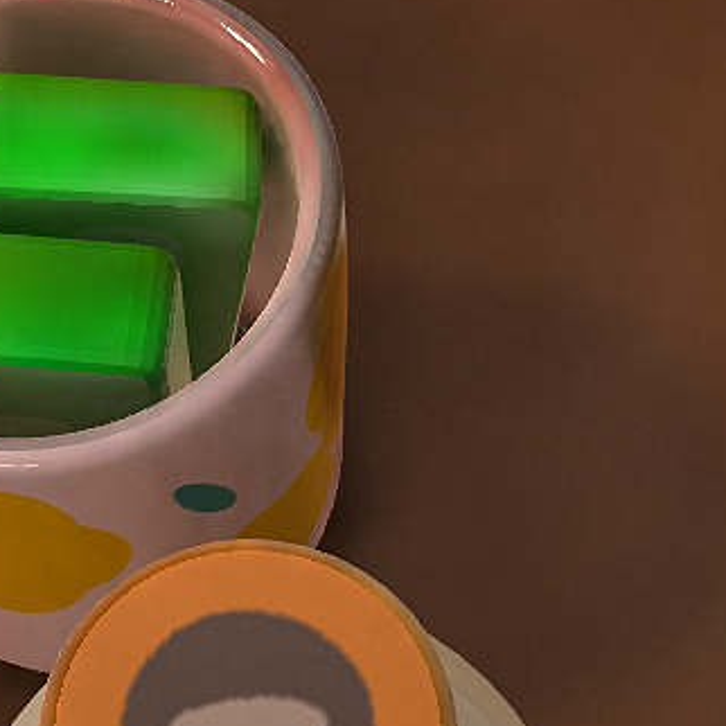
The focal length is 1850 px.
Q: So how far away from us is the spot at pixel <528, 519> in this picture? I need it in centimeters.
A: approx. 37.7 centimeters
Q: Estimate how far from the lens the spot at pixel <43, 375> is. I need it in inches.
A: approx. 11.1 inches
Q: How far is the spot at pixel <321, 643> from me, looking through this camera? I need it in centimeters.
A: approx. 14.0 centimeters
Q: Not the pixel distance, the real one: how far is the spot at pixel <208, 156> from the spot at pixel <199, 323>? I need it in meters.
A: approx. 0.042 meters
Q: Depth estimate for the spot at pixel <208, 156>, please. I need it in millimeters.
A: approx. 301 millimeters
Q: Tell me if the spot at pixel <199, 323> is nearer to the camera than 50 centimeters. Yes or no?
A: yes
